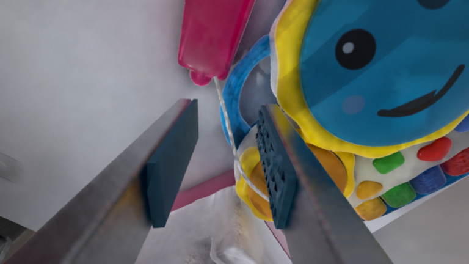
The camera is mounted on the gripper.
* **lateral and vertical end effector move to pixel x=196, y=174:** left by 3.3 centimetres, then down by 7.9 centimetres
* **planar fingertip move to pixel x=219, y=3:** left by 0.5 centimetres, then up by 5.3 centimetres
* **Vertical TCP aim correction toward pixel x=466, y=145 (wrist cam):** down
* **L/R of pixel x=466, y=145 w.r.t. gripper:** right
